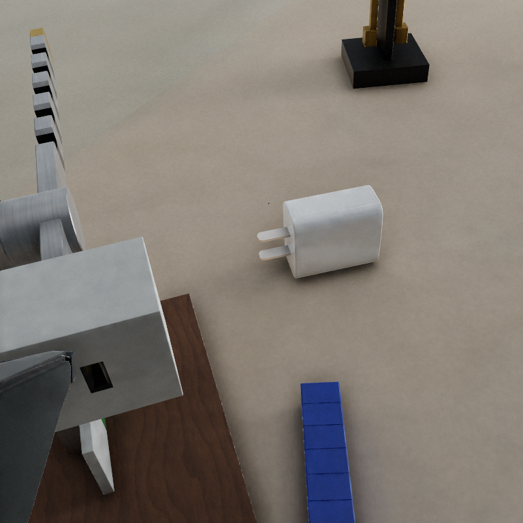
How far left or right of the fingertips is the white charger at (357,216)? Say it as you would aloud.

three centimetres right

How far left or right of the fingertips is the spot at (150,157)? Say it as you would aloud.

nine centimetres left

How far left or right of the fingertips is the spot at (360,78)? Say it as you would aloud.

six centimetres right

The spot at (247,509): how do the jaws need to move on all three axes to get there? Say it as you would aloud.

one centimetre left, eleven centimetres down, eight centimetres forward

Along the approach vector, what's the offset from the TCP to the spot at (150,157)? Say it as you would aloud.

thirty-one centimetres

After going 10 centimetres forward, am I still short of the white charger?

yes

From the fingertips, how far forward (along the gripper axis) is the spot at (360,78)? Say it as you would aloud.

thirty-eight centimetres

